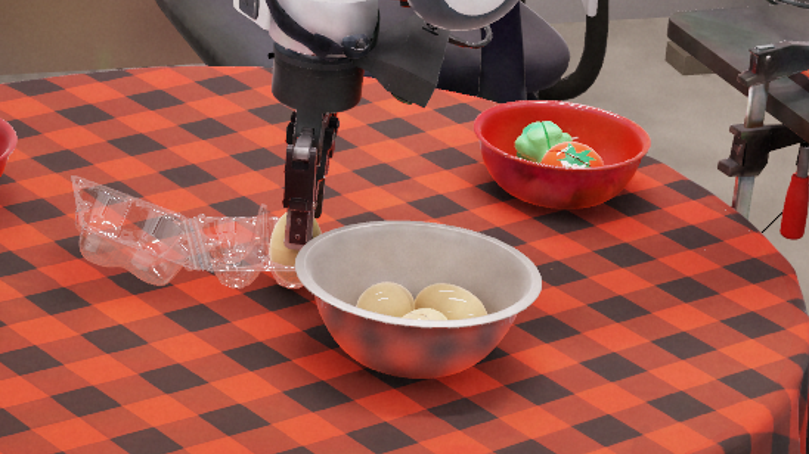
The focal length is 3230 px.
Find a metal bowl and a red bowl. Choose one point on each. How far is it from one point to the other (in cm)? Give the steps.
Metal bowl: at (434, 246), depth ~ 267.3 cm
Red bowl: at (626, 137), depth ~ 298.4 cm
Offset across the image ~ 18.8 cm
Depth offset = 298.4 - 267.3 = 31.1 cm
Straight-line distance = sqrt(offset across the image**2 + depth offset**2) = sqrt(18.8**2 + 31.1**2) = 36.3 cm
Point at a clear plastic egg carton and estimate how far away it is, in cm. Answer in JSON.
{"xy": [148, 226], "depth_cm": 274.1}
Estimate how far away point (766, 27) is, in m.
3.133
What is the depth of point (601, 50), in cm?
416.8
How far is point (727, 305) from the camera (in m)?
2.767
